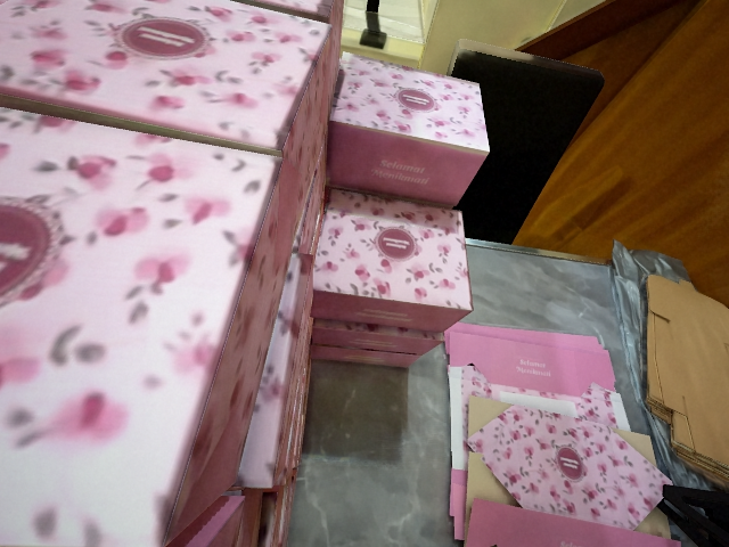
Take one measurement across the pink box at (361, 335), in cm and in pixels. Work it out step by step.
Physical size ≈ 14.1 cm
Endpoints: (312, 330), (438, 344)
Size in the image = sqrt((438 - 312)^2 + (344 - 330)^2) = 127 px
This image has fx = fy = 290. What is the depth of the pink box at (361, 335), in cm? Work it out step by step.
Distance = focal length * physical size / size in the image = 290 * 14.1 / 127 = 32.2 cm
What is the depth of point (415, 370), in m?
0.436
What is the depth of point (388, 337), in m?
0.318
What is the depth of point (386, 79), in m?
0.284
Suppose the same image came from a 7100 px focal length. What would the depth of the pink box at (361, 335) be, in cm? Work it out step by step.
Distance = focal length * physical size / size in the image = 7100 * 14.1 / 127 = 788.3 cm
